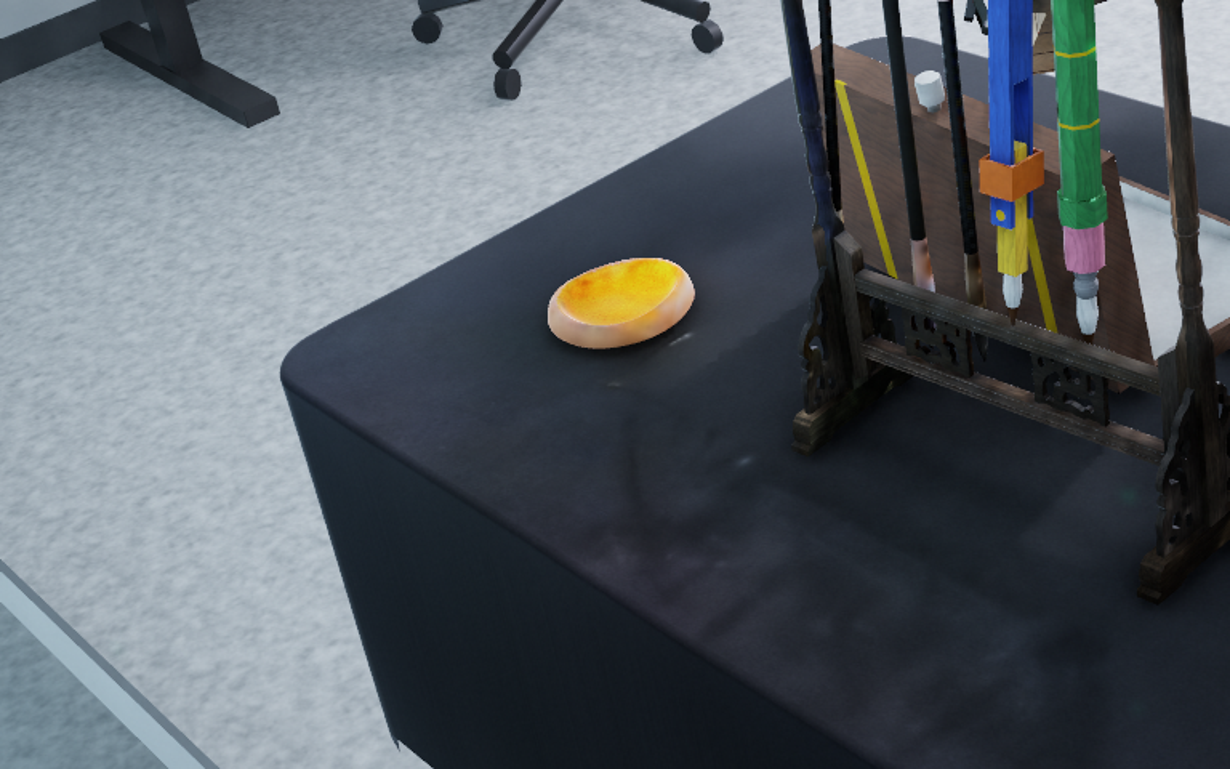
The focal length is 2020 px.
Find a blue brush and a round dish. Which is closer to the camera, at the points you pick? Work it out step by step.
Blue brush: at (1009, 119), depth ~ 105.6 cm
Round dish: at (651, 290), depth ~ 143.4 cm
Compare the depths: 105.6 < 143.4
Answer: blue brush
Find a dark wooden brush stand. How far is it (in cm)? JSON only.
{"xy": [1206, 470], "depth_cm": 106.7}
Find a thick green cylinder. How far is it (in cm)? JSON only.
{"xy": [1070, 18], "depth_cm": 99.5}
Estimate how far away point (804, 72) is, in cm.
115.0
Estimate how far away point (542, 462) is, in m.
1.29
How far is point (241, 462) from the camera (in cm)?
273.8
